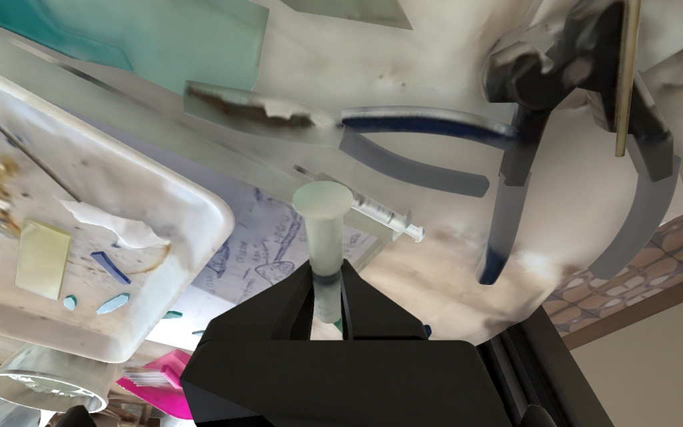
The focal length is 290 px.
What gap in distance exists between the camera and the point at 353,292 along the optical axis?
9.9cm

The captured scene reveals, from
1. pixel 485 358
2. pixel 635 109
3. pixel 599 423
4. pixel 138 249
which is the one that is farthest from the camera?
pixel 485 358

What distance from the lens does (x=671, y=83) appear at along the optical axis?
0.141 meters

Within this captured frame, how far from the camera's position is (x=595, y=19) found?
0.117m

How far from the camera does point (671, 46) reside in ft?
0.398

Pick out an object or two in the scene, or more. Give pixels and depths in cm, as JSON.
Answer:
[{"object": "nippers", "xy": [596, 43], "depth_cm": 12.3}, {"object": "syringe", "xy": [323, 217], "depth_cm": 10.4}, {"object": "pliers", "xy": [261, 119], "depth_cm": 14.1}, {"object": "white tissue", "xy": [132, 233], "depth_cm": 19.6}, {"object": "yellow strip", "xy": [46, 277], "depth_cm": 22.8}]

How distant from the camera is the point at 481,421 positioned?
5.5cm

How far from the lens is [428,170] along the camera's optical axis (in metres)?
0.166

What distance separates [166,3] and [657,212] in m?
0.294

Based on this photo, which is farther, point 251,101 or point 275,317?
point 251,101

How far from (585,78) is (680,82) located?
5.4 cm

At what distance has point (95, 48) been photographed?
0.436 feet

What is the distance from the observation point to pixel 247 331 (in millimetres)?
74

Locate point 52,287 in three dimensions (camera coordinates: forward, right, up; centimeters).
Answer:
(23.7, -23.6, -6.1)

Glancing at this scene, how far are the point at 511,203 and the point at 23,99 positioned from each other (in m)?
0.257

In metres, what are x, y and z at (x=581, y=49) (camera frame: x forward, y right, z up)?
(0.124, 0.103, 0.070)

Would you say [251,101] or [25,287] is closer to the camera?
[251,101]

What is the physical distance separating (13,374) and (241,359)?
38.6cm
